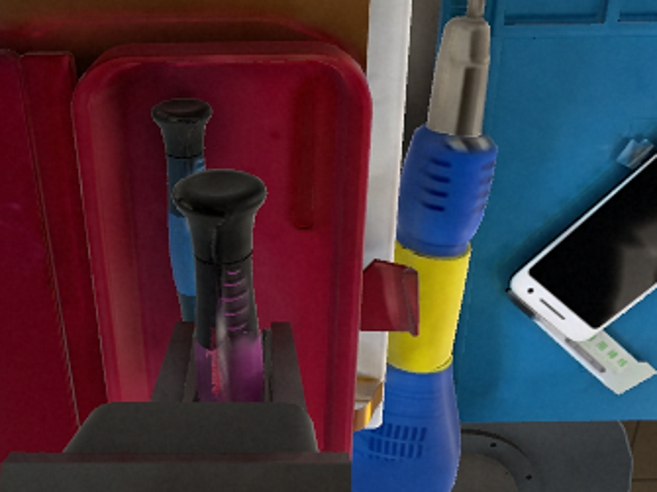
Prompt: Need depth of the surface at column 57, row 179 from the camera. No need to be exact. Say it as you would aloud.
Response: Seventeen centimetres

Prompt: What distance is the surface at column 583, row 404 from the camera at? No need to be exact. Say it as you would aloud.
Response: Thirty-six centimetres

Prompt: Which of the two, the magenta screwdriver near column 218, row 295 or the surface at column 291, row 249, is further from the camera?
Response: The surface at column 291, row 249

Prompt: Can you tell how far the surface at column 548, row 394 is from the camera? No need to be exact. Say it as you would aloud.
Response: Thirty-six centimetres

